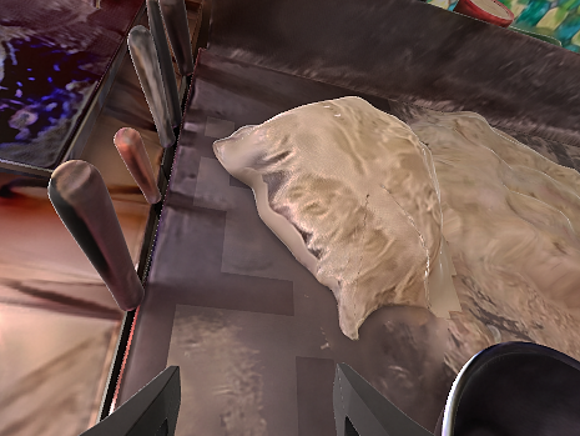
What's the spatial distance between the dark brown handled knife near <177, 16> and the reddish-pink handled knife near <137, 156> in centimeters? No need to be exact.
19
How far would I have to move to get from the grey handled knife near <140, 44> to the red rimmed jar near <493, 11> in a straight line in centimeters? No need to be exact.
44
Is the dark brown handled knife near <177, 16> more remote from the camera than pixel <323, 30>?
no
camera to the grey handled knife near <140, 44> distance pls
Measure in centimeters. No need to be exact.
28
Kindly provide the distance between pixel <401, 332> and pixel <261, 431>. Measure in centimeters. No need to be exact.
15
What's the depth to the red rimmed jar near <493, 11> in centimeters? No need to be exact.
47
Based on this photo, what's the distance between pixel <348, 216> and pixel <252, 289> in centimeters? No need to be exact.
10
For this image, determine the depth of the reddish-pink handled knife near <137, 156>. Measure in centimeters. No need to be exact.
25
